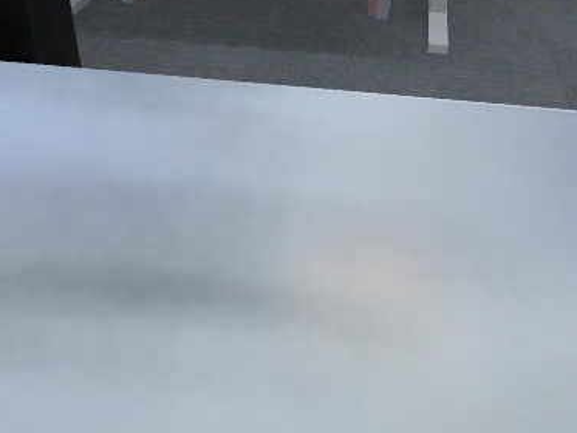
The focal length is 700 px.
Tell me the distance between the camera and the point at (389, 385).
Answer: Around 35.2 cm.
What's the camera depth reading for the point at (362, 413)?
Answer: That's 33.9 cm.
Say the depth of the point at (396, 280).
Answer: It's roughly 41.4 cm from the lens.
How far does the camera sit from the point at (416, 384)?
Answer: 35.3 cm or so.
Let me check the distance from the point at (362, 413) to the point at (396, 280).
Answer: My estimate is 9.8 cm.
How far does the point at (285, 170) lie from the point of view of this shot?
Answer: It's 50.8 cm away.
